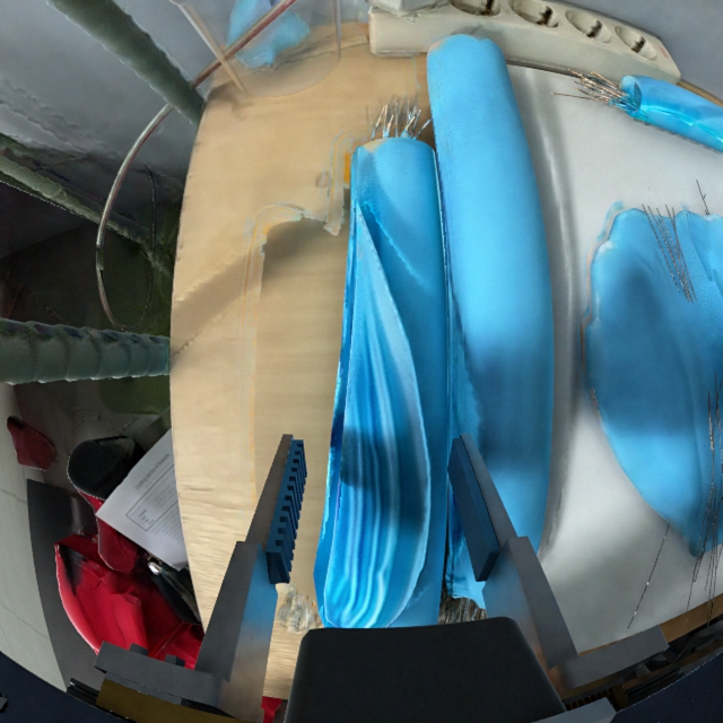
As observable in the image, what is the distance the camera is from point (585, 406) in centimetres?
16.0

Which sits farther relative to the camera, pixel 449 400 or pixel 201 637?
pixel 201 637

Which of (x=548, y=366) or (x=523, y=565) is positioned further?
(x=548, y=366)

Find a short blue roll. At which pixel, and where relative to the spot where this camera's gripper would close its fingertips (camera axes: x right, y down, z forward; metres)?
(680, 111), offset (0.209, -0.202, 0.008)

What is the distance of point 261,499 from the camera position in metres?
0.093

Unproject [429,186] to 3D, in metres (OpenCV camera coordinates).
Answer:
(0.030, -0.076, 0.144)

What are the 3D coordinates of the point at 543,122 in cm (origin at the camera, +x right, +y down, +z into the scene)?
(11.1, -14.5, 16.7)

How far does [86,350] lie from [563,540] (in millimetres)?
252

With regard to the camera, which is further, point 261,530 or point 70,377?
point 70,377

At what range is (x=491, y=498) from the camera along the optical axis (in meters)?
0.093

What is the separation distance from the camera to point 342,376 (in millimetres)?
142

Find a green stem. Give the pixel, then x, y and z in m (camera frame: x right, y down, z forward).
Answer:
(52, 343), at (-0.121, -0.007, 0.105)

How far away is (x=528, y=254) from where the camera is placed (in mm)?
132

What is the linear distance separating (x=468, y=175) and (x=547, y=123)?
0.321 ft

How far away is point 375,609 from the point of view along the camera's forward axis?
0.116 meters

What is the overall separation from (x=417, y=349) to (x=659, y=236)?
172 millimetres

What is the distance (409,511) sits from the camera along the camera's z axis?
0.366 ft

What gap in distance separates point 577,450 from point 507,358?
0.077 meters

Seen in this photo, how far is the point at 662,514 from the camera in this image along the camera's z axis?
0.488 feet
